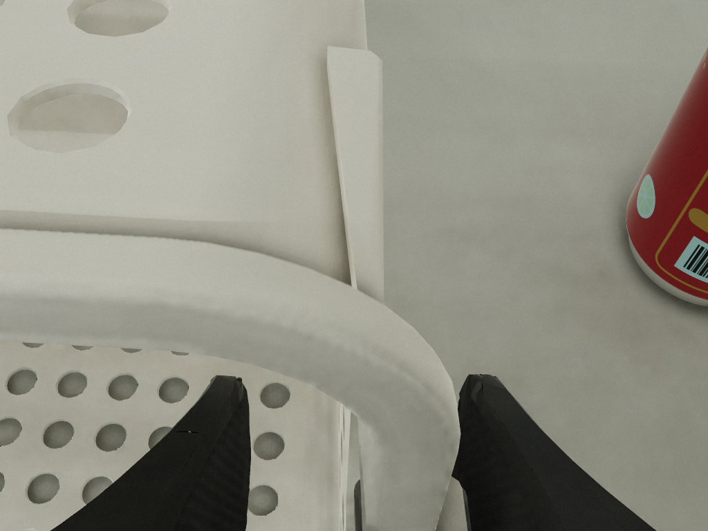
- pixel (301, 15) depth from viewpoint (mm): 74
- distance pixel (283, 18) to pixel (281, 10) (mm): 1
- pixel (648, 81) depth from viewpoint (mm): 312
- distance between pixel (301, 15) and pixel (693, 149) (mm): 170
- estimated depth of pixel (267, 210) (mm): 55
- direct distance pixel (648, 81)–pixel (448, 307) (mm): 141
- depth to pixel (281, 10) (mm): 73
- nearest pick (pixel (283, 18), pixel (693, 149)): pixel (283, 18)
